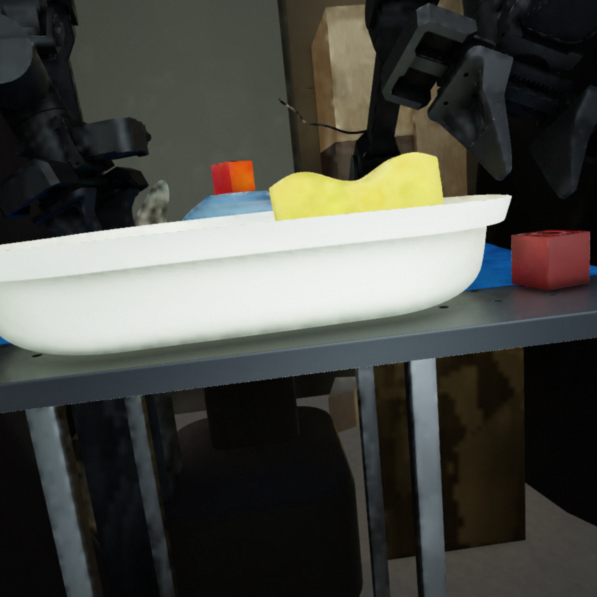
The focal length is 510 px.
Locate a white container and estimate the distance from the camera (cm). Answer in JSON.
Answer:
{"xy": [370, 273], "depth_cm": 23.1}

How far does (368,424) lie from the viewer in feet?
2.094

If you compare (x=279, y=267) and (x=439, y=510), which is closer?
(x=279, y=267)

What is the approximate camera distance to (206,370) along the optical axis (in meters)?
0.224

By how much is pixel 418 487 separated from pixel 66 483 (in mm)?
266

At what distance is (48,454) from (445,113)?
37.2 cm

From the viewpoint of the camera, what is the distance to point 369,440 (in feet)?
2.107

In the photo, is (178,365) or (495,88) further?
(495,88)

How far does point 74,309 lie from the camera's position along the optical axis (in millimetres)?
216

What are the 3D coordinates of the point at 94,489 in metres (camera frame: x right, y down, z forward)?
(-0.362, 0.340, 0.914)

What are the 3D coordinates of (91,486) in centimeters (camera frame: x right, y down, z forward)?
(-36.8, 33.4, 91.2)

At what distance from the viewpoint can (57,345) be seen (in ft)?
0.743

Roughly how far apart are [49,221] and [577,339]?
1.460ft

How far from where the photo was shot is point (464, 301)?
11.05 inches

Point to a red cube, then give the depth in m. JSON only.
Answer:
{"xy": [537, 268], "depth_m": 0.287}

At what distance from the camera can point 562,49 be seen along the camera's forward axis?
0.349 meters

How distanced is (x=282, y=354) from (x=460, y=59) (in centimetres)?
23.4

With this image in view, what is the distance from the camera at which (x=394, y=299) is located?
238 mm

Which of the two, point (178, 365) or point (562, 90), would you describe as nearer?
point (178, 365)
